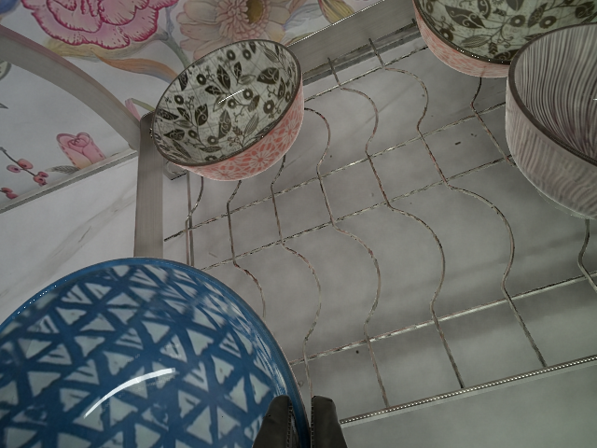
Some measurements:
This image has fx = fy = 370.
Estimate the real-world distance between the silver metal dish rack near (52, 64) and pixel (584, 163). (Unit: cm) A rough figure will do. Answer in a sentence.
From the silver metal dish rack near (52, 64) to pixel (584, 163) it is 31 cm.
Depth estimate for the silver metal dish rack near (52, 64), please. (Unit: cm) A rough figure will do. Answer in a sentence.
The image puts the silver metal dish rack near (52, 64) at a depth of 26 cm.
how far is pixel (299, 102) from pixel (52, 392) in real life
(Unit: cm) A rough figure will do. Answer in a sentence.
Measured in 3D, the distance from pixel (52, 392) to pixel (299, 102) is 20 cm.
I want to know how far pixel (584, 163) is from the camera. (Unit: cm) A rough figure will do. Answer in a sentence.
The camera sees pixel (584, 163) at a depth of 14 cm.
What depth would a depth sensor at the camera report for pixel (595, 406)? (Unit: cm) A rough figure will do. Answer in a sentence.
From the viewpoint of this photo, pixel (595, 406) is 19 cm away.
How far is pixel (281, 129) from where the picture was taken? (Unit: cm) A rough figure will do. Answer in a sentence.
Measured from the camera, pixel (281, 129) is 23 cm away.
